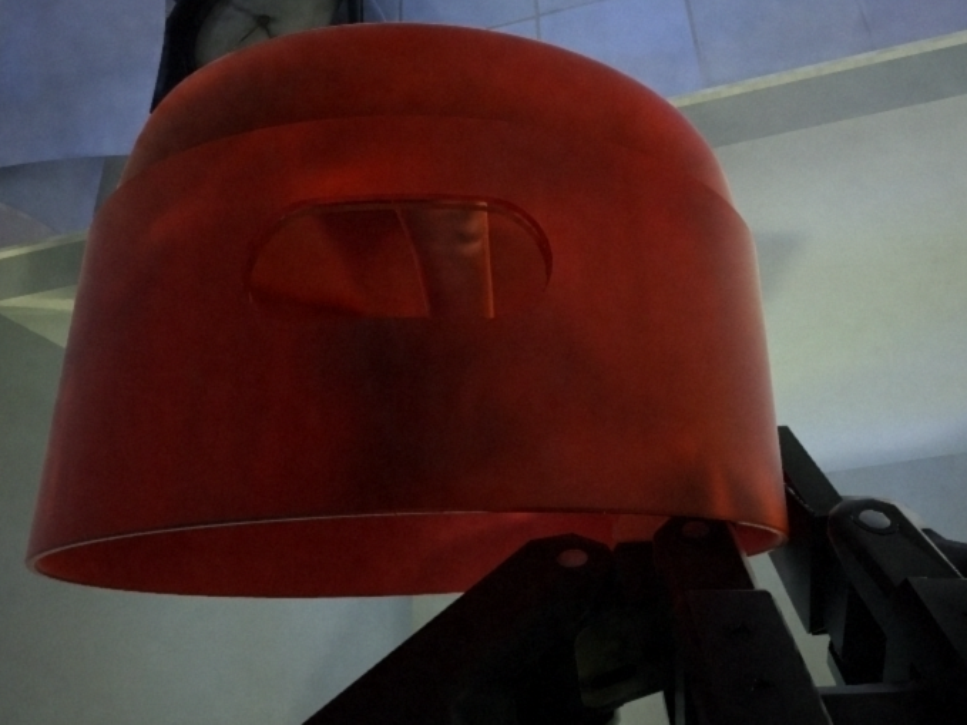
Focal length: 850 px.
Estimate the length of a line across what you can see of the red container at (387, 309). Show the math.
Real span ≈ 9.8 cm
Edges: (71, 319), (761, 298)
Span in the image = √((761 - 71)² + (319 - 298)²) = 690 px
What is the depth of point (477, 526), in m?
0.207
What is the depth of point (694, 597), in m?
0.099
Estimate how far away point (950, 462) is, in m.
0.429
